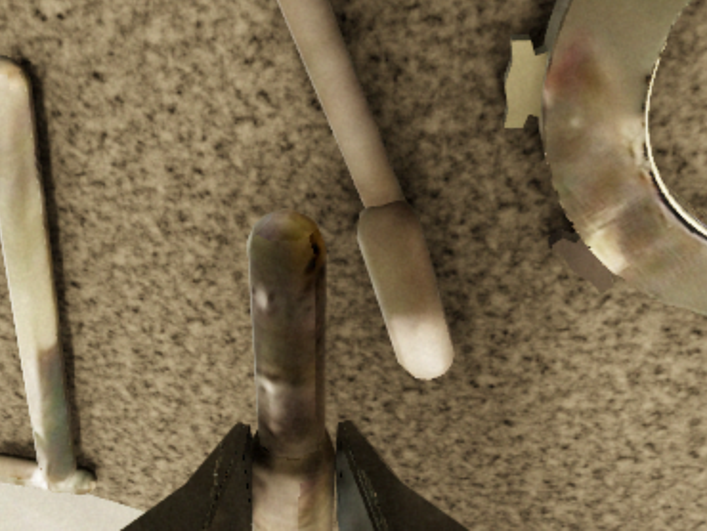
The gripper needs to line up with the circular metal ring at x=635, y=226; what side-to-side move does that take? (in cm) Reply in plain English.
Close to 7.2 centimetres to the right.

The gripper must shift which way to line up with the bar at x=4, y=117, left or right? Reply in plain English.
Left, no doubt.

If the hand keeps moving straight where it points, how far until the fingertips are level with the bar at x=4, y=117? (in cm) Reply in plain English.
5.8 centimetres.

